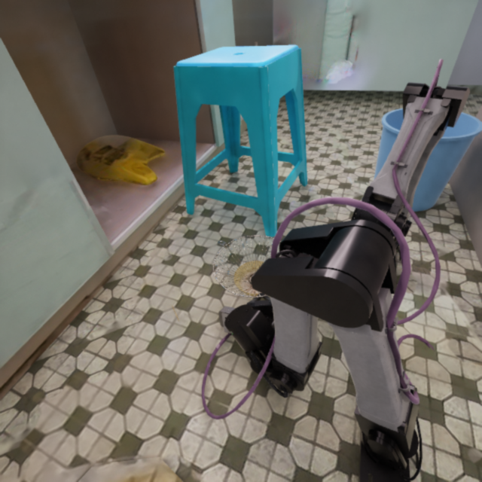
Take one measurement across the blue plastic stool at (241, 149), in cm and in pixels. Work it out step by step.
Physical size ≈ 45.6 cm
Endpoints: (236, 46), (244, 206)
Size in pixels = sqrt((244 - 236)^2 + (206 - 46)^2) = 160 px
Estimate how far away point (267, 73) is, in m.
0.647
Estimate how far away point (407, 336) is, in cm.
48.3
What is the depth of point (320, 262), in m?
0.258
